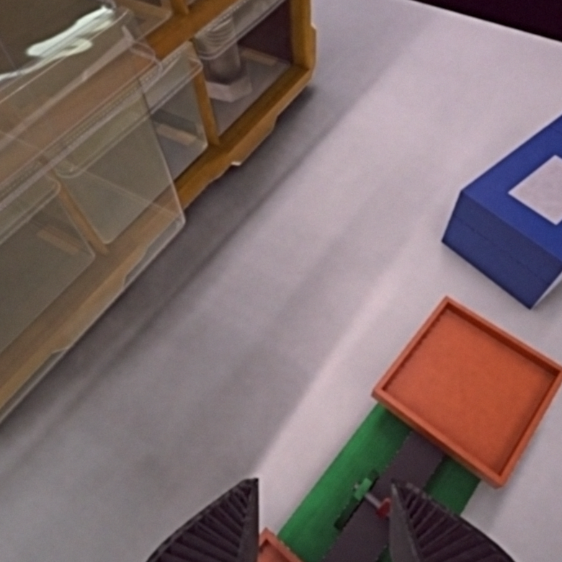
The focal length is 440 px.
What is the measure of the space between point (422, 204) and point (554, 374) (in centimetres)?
16.4

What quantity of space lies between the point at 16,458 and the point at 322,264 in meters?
0.219

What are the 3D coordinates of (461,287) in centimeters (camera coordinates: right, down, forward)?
(12.3, 0.5, 29.5)

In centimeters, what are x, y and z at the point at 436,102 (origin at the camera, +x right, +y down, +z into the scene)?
(14.2, -16.2, 40.3)

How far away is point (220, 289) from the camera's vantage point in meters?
0.308

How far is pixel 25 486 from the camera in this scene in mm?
247

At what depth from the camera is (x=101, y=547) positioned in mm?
227

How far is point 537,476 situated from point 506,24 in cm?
139.0

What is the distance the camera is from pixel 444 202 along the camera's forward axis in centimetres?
33.8

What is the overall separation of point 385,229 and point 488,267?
77 millimetres

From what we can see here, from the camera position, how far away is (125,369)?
28.1 centimetres

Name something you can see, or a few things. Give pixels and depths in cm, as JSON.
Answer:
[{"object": "blue box", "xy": [534, 217], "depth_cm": 25.8}]

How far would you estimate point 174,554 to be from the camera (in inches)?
4.48

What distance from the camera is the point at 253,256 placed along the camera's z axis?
322 millimetres

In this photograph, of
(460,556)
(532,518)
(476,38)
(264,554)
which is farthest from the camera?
(476,38)

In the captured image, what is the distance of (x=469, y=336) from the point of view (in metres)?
0.233

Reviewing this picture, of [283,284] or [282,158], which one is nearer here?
[283,284]

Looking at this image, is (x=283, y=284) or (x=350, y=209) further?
(x=350, y=209)
